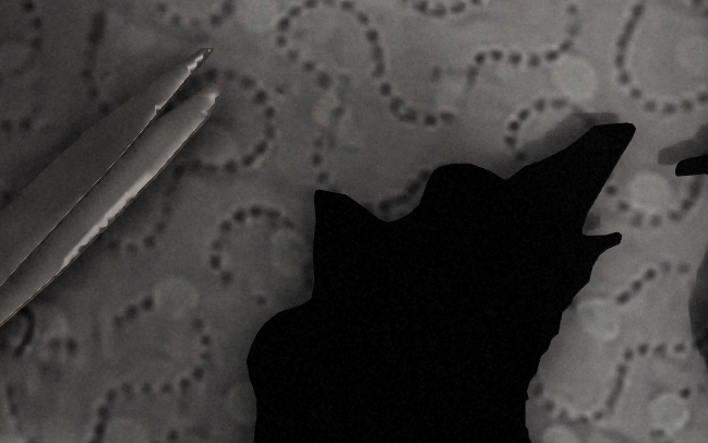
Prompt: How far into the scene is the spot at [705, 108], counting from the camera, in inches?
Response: The depth is 8.8 inches.

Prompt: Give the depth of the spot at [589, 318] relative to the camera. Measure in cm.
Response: Approximately 22.4 centimetres.

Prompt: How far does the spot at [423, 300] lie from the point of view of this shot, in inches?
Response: Close to 8.0 inches.

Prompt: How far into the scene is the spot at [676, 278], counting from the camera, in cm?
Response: It's about 22.5 centimetres away.

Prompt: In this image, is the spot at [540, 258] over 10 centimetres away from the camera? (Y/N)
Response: Y

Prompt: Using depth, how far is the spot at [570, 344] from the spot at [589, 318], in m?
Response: It's about 0.007 metres.

